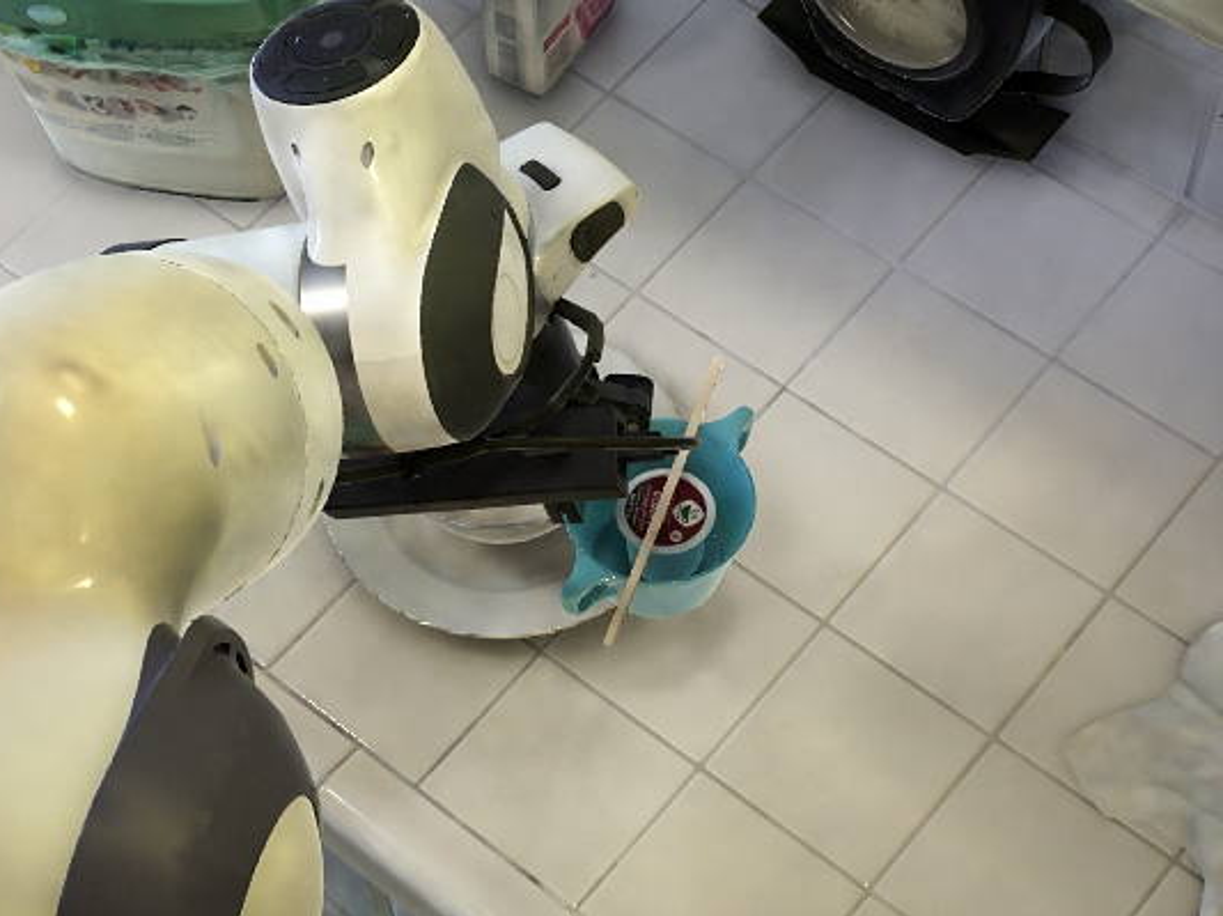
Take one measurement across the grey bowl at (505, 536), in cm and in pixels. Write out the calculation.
Real size ≈ 6.1 cm
Edge pixels: (438, 524), (550, 530)
Apparent size = sqrt((550 - 438)^2 + (530 - 524)^2) = 112 px
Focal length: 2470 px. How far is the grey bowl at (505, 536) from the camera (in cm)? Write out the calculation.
Distance from the camera = focal length * real size / apparent size = 2470 * 6.1 / 112 = 134.5 cm
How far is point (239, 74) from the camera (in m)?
1.44
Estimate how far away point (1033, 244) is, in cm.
149.3
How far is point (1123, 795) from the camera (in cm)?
129.8
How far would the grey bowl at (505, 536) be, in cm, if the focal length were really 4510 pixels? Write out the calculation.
Distance from the camera = focal length * real size / apparent size = 4510 * 6.1 / 112 = 245.6 cm
